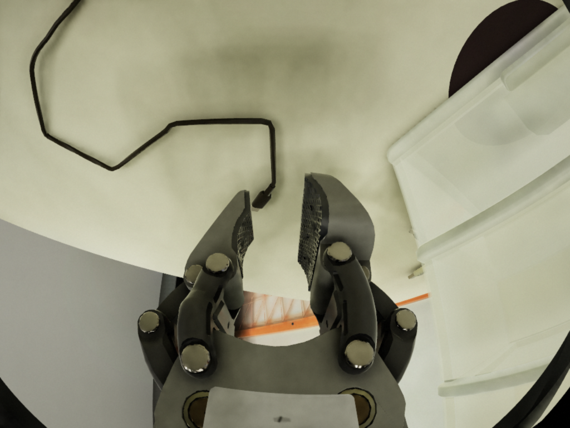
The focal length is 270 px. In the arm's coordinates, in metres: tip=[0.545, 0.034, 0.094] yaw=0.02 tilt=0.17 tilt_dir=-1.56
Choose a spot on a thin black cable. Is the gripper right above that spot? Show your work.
Thin black cable: at (256, 205)
Spot straight below the gripper: (275, 154)
Error right in the image ≈ -0.014 m
Error up in the image ≈ -0.048 m
Image right, in the arm's axes = (cos(yaw), sin(yaw)) = (cos(0.02), sin(0.02)) = (1.000, 0.020)
Image up, in the arm's axes = (-sin(yaw), cos(yaw)) = (-0.020, 1.000)
Move = error right · image right + error up · image up = -0.014 · (1.000, 0.020) + (-0.048) · (-0.020, 1.000) = (-0.013, -0.048) m
Goal = tip + move = (0.545, 0.034) + (-0.013, -0.048) = (0.532, -0.014) m
Length of the move = √((-0.013)² + (-0.048)²) = 0.050 m
Lined up (within 0.02 m)? 0.050 ≥ 0.02, so no
